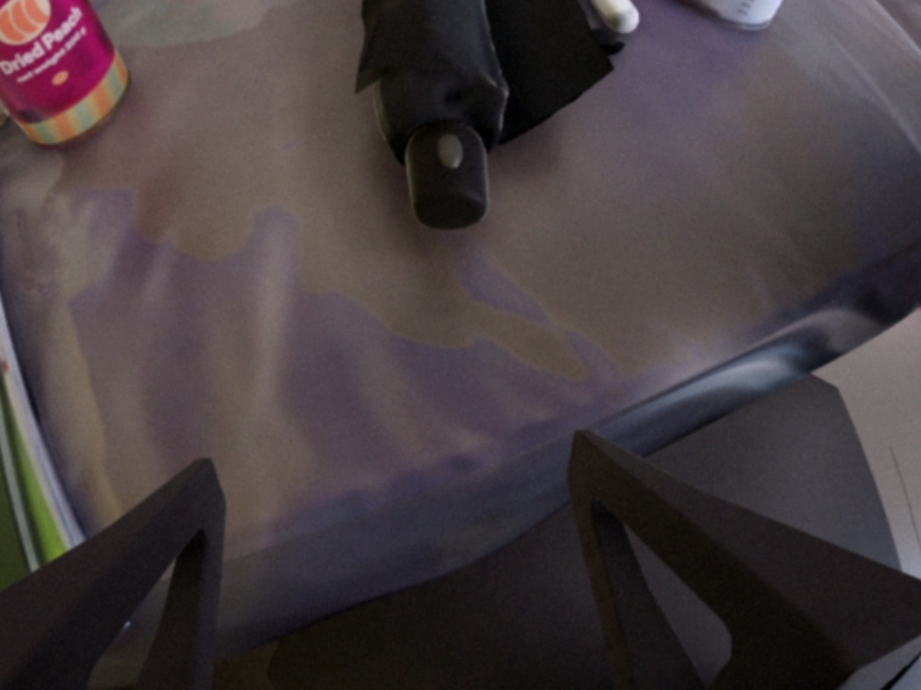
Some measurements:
Operator: offset fingertips→the book near <36, 501>, gripper frame, all three axes
In centimeters, please. Format: JSON Positive means left and down and forward.
Robot: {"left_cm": 14.7, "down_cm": 7.7, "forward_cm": 6.0}
Operator: How far does the hand need to go straight ahead to be even with the white small case near <613, 5>, in centimeters? Format: JSON
Robot: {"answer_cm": 27.6}
Operator: Where's the magenta snack can near <63, 39> relative to you, gripper frame, all three ways, in centimeters? Format: JSON Use signs: + is left and down and forward.
Robot: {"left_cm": 16.6, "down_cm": -10.5, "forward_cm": 20.6}
